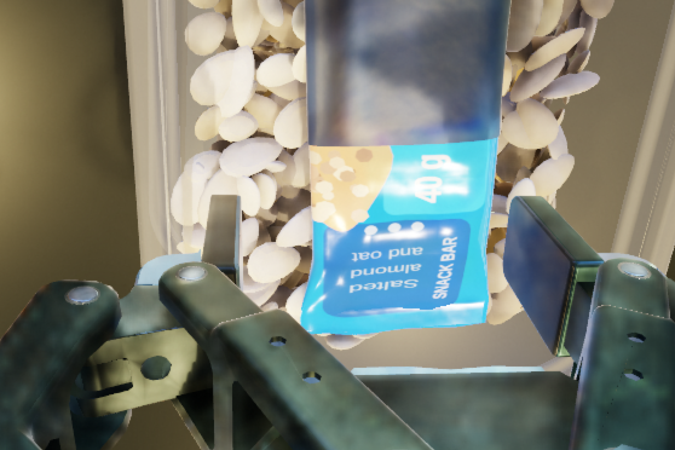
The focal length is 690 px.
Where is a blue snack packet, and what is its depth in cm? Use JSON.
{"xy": [410, 59], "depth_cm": 18.0}
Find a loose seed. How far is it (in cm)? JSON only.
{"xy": [299, 229], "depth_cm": 20.7}
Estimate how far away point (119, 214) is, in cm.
25.9
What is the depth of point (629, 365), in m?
0.092
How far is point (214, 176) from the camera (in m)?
0.198
